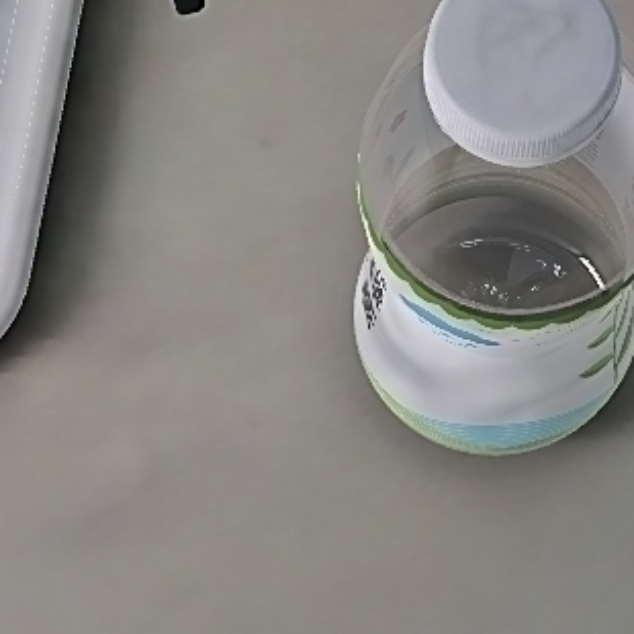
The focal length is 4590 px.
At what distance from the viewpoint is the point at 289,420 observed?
1143mm

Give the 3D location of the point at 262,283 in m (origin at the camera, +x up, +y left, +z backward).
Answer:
(0.008, 0.014, -1.152)

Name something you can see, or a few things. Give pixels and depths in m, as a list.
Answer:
- white bottle cap (502,31): 0.932 m

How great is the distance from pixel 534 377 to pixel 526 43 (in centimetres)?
15.8

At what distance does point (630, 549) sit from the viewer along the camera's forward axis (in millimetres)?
1133

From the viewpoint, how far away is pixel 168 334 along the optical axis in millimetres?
1149

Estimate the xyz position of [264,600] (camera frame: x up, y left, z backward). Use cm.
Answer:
(-7.0, 1.3, -113.1)

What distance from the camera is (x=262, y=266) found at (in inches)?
45.41

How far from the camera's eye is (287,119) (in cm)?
116.4

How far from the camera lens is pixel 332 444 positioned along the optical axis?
3.744ft

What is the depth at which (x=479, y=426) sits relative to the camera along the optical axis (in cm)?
110.4

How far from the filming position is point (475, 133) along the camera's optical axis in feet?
3.054

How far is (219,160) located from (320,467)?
84 mm
